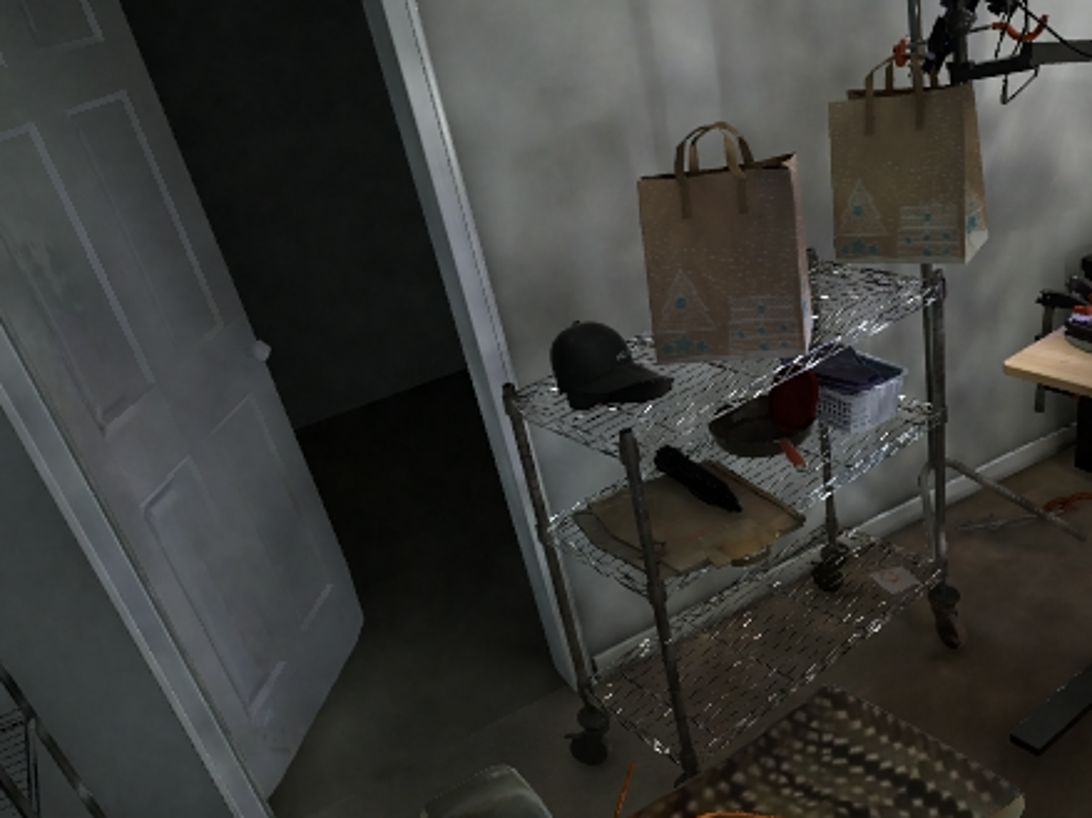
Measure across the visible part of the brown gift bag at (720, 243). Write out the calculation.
True span ≈ 32.0 cm
Endpoints: (644, 251), (805, 235)
Apparent span = √((805 - 644)² + (251 - 235)²) = 162 px
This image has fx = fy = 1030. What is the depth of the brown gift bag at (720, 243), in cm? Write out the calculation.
Depth = focal length · true span / apparent span = 1030 · 32.0 / 162 = 203.5 cm
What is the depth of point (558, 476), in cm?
253.9
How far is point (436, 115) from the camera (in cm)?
204.0
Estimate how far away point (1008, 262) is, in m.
3.043
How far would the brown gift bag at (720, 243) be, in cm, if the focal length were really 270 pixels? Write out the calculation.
Depth = focal length · true span / apparent span = 270 · 32.0 / 162 = 53.3 cm
